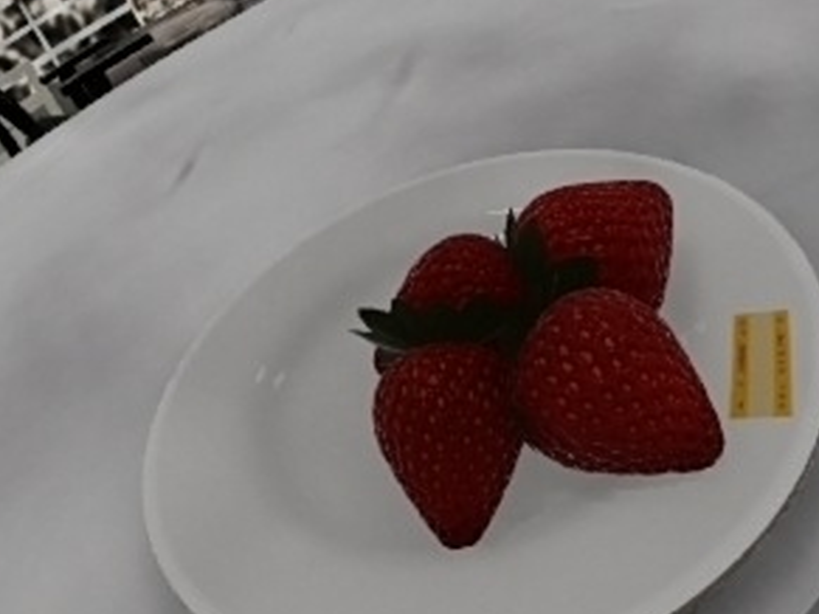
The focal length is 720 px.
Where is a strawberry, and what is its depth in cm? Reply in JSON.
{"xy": [434, 418], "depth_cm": 11.8}
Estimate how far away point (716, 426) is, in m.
0.10
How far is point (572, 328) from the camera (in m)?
0.11
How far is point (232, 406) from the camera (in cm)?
17.2
